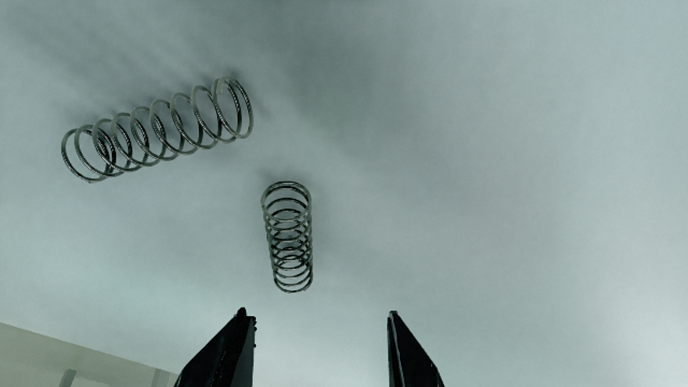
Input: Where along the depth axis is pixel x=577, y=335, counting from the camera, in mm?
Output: 236 millimeters
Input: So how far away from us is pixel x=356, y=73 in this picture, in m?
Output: 0.108 meters
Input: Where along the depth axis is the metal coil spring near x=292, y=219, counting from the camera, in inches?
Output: 5.1 inches
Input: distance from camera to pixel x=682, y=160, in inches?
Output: 5.1 inches
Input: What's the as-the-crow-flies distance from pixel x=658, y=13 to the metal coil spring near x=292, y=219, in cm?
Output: 10.3 centimeters
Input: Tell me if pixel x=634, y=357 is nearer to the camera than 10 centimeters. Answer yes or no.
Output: no
